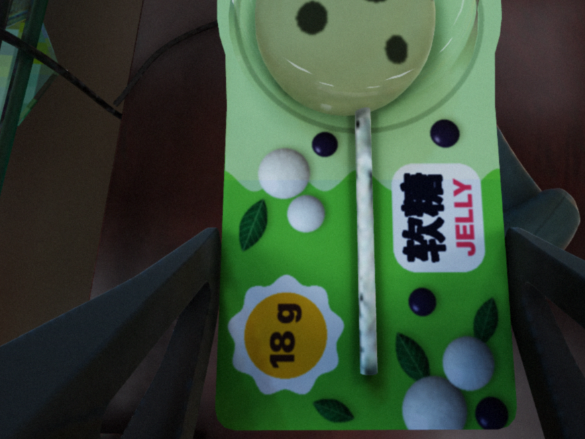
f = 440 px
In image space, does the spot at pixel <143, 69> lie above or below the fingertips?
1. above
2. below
1. above

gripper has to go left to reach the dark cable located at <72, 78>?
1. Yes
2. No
1. Yes

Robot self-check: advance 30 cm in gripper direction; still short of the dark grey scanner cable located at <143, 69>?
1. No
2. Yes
1. No

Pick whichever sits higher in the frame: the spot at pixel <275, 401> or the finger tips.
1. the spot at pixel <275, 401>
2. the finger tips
2. the finger tips

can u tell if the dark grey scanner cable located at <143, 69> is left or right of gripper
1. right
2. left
2. left

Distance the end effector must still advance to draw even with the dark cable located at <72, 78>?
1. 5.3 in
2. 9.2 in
1. 5.3 in

